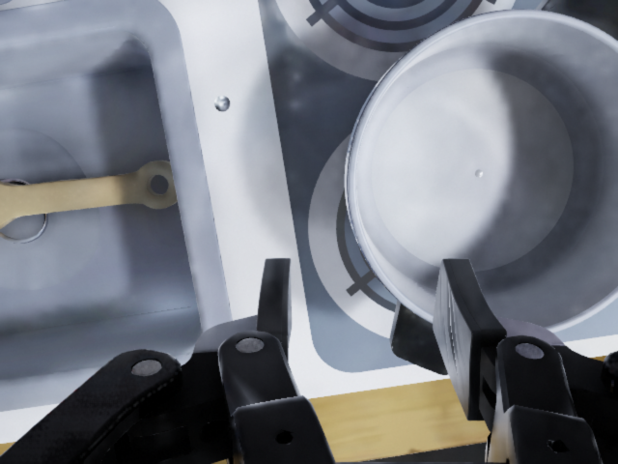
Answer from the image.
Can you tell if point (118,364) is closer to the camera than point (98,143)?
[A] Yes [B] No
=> A
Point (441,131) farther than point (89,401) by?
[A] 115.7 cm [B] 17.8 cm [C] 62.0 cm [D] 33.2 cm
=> B
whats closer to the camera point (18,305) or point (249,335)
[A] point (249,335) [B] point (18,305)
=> A
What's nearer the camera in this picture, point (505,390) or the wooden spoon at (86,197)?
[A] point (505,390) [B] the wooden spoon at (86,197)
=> A
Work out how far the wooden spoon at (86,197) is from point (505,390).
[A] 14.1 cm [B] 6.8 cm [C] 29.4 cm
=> C
